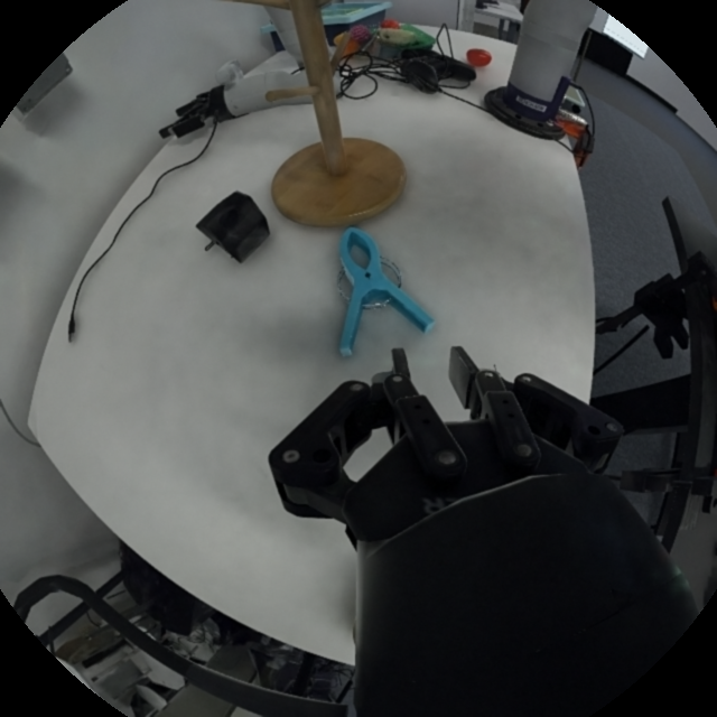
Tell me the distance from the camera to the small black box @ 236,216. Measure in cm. 24.7
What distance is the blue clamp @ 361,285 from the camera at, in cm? 24.4
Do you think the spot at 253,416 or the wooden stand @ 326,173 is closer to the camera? spot at 253,416
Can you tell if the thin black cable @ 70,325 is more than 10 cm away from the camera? yes
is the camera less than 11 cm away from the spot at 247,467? no
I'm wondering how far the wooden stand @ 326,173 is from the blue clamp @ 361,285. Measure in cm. 16.9
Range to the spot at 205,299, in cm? 28.2
